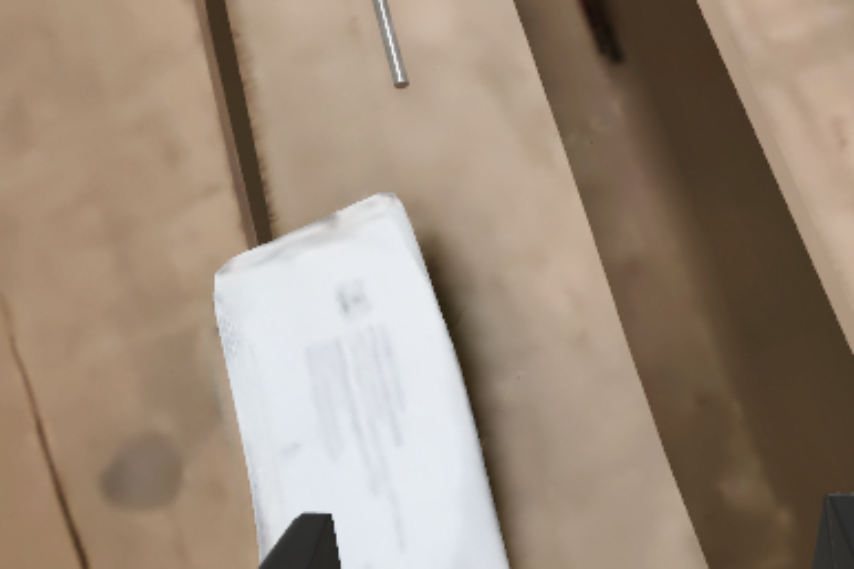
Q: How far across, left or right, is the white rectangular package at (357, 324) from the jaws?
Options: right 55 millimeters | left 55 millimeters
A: left 55 millimeters
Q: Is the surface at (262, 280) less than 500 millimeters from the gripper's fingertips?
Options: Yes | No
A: Yes
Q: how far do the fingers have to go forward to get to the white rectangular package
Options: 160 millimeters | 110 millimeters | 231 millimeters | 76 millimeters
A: 160 millimeters
